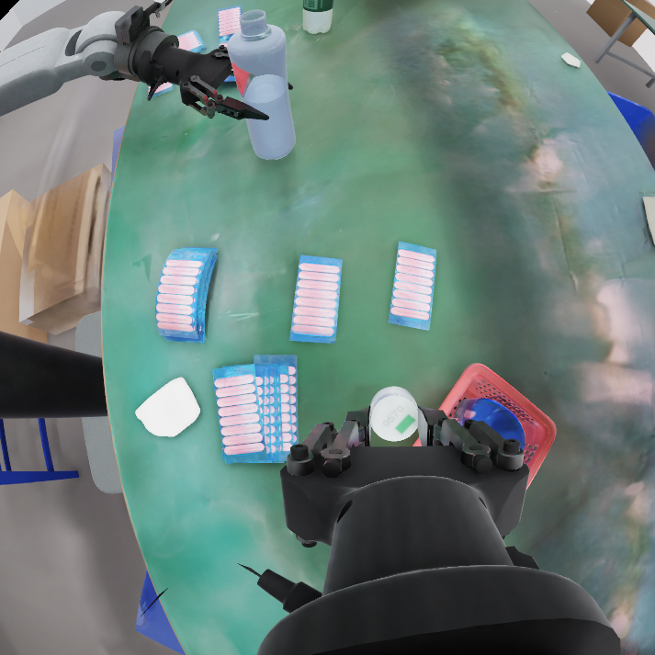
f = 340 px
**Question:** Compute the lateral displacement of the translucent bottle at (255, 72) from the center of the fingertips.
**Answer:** left: 13.5 centimeters

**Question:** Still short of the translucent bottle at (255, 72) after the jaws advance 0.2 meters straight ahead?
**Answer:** no

